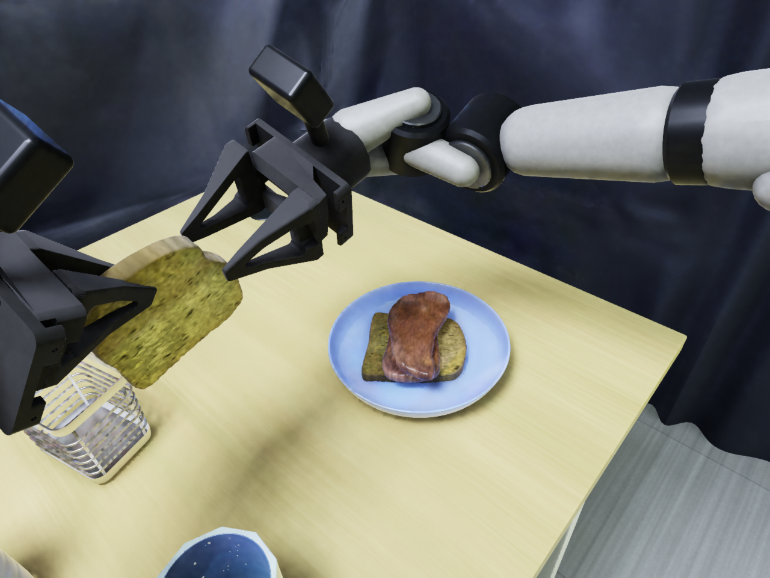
teleop here, will the steak at 420,321 fit between the pads at 40 millimetres open? Reply YES or NO. NO
camera to the steak at 420,321 distance pls
(in millimetres) Just the number. 603
